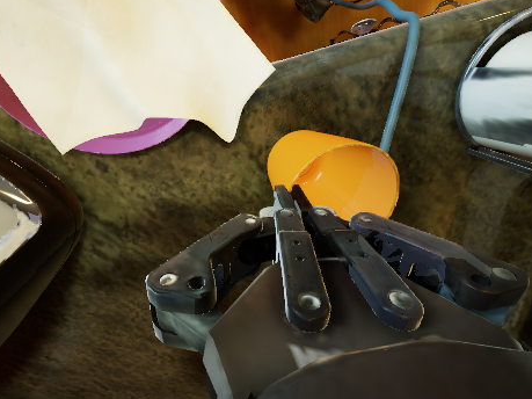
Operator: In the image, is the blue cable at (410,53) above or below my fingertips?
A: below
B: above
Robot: B: above
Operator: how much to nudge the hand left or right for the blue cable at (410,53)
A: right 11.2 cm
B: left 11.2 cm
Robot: A: right 11.2 cm
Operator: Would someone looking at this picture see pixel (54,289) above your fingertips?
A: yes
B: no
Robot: B: no
